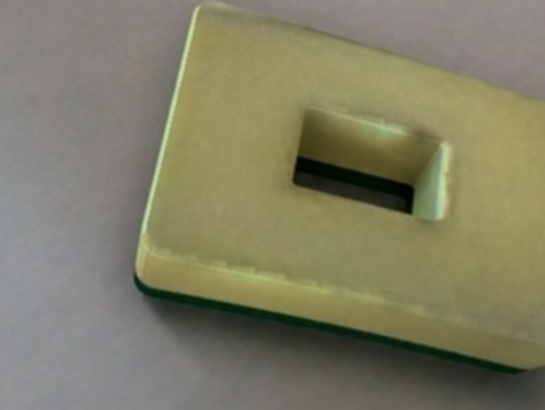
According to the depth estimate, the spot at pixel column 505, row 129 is 15.6 cm from the camera.
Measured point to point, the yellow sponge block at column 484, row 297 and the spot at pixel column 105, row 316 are 8.1 cm apart.
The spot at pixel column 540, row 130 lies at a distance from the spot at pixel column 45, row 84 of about 12.4 cm.
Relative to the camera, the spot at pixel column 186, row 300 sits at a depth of 14.6 cm.
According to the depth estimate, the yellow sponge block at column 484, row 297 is 13.3 cm from the camera.
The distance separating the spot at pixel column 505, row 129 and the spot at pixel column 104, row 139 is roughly 9.8 cm.
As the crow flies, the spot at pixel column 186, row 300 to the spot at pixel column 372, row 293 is 4.3 cm.
